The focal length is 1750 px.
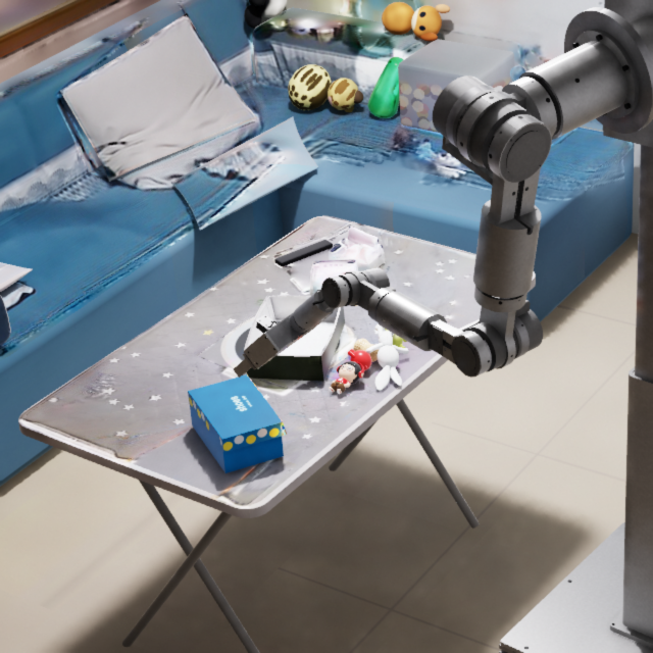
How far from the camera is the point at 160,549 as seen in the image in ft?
15.709

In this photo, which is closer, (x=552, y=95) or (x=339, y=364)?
(x=552, y=95)

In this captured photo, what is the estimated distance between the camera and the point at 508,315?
115.82 inches

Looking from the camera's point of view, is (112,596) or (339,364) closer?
(339,364)

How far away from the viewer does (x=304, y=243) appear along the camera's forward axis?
4715mm

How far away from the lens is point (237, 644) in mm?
4424

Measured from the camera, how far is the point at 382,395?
403.0 centimetres

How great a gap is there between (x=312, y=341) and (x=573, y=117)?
153.1 cm

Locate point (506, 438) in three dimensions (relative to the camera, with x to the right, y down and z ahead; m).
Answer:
(0.529, 0.328, 5.146)

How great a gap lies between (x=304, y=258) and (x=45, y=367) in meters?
0.909

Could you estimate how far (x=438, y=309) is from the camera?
4357 millimetres

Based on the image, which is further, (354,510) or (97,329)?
(97,329)

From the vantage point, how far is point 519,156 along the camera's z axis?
9.067ft

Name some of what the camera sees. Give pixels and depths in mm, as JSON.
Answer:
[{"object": "white plush rabbit", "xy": [384, 354], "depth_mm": 4097}, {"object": "black remote control", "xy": [314, 249], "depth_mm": 4648}, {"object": "blue box", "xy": [224, 420], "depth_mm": 3808}]

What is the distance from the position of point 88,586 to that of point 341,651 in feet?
2.436

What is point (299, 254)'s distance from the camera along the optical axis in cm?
462.7

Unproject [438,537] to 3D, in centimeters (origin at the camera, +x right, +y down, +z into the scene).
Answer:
(30.3, 57.1, 475.4)

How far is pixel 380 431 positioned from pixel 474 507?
48.1 centimetres
